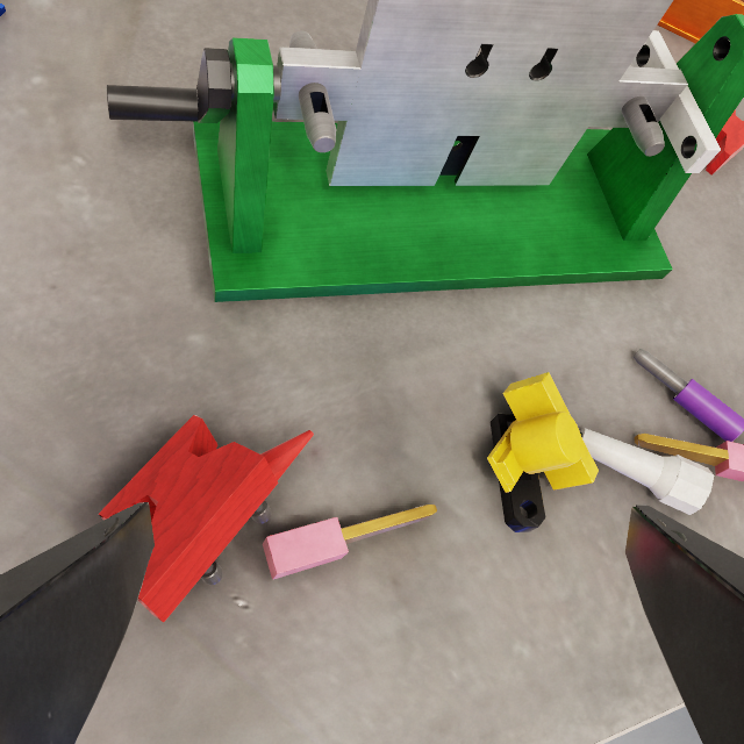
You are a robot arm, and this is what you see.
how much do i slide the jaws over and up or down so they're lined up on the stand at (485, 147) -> Right by 1.8 inches and up by 2.5 inches
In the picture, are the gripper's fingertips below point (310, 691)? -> No
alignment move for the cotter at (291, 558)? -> Left by 1.5 inches and down by 3.3 inches
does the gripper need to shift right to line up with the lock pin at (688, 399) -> Yes
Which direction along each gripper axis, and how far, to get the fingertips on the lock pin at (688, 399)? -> Right by 6.0 inches, down by 2.3 inches and forward by 8.4 inches
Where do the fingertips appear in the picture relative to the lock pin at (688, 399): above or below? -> Below
